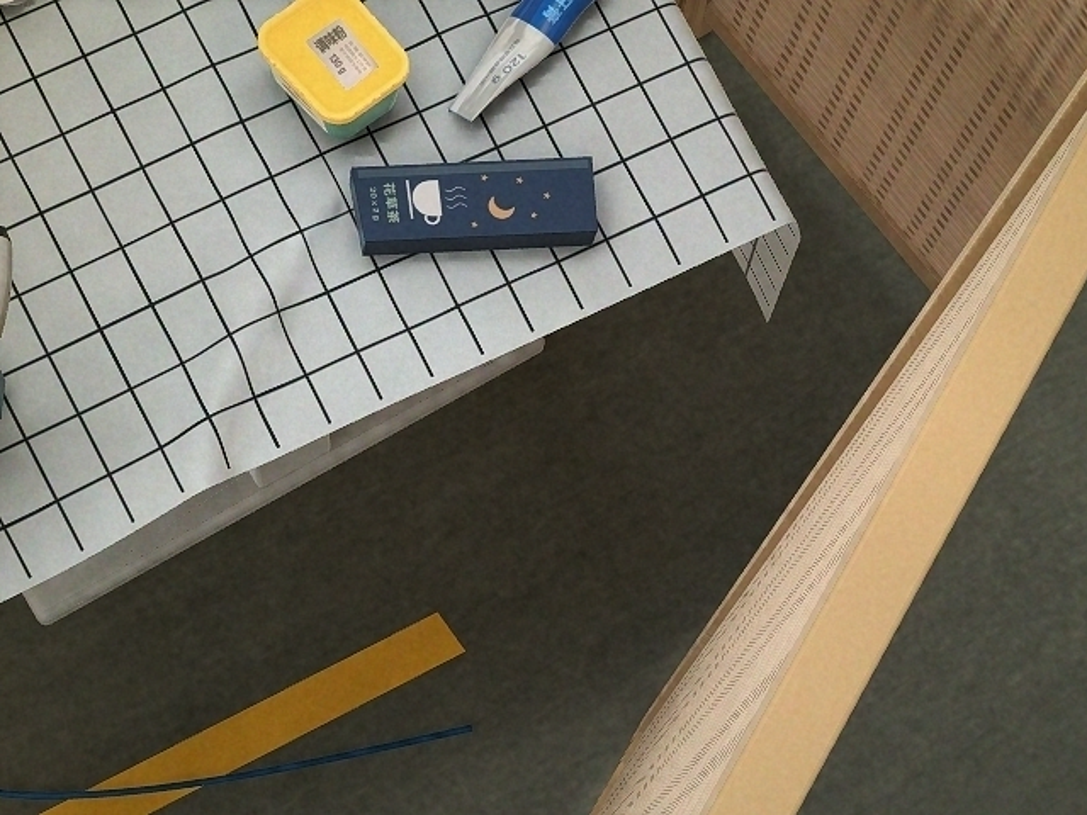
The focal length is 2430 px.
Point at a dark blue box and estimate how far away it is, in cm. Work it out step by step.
Location: (523, 201)
Edges: (355, 211), (596, 200)
Apparent size = √((596 − 355)² + (211 − 200)²) = 241 px
Actual size ≈ 16.4 cm
Distance from the camera = focal length × actual size ÷ apparent size = 2430 × 16.4 ÷ 241 = 165.4 cm
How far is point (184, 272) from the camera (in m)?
1.65
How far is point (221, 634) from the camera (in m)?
2.32
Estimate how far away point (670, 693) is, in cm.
203.7
